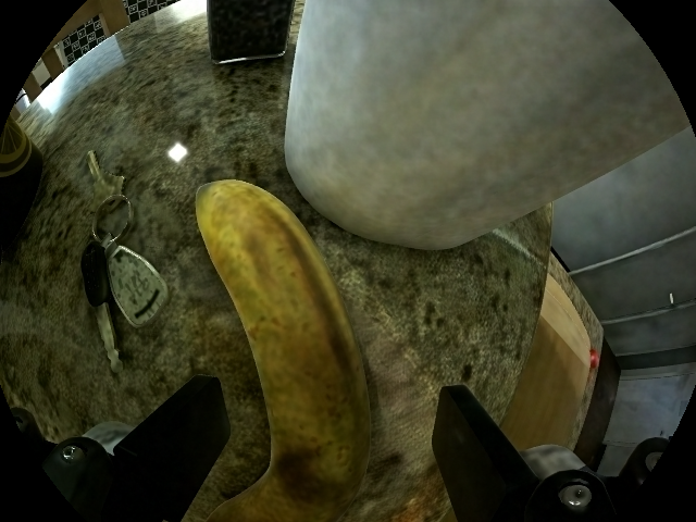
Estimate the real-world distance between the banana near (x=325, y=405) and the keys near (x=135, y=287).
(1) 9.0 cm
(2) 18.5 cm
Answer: (1) 9.0 cm
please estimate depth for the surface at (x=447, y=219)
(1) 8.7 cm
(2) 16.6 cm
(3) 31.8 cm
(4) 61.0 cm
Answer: (1) 8.7 cm
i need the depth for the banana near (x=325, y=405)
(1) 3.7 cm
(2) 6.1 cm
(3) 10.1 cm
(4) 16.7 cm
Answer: (2) 6.1 cm
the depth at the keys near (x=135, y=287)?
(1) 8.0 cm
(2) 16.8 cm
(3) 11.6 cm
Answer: (1) 8.0 cm
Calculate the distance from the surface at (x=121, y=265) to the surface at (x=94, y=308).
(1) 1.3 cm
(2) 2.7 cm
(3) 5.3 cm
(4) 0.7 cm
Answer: (2) 2.7 cm
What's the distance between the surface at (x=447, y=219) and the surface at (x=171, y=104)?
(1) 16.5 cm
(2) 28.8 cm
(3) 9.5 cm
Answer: (1) 16.5 cm
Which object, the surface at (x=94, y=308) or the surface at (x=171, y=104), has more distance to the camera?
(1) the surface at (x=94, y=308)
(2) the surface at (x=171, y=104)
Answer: (2) the surface at (x=171, y=104)
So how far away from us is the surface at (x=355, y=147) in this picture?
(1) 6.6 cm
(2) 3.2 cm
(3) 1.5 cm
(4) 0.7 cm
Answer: (1) 6.6 cm
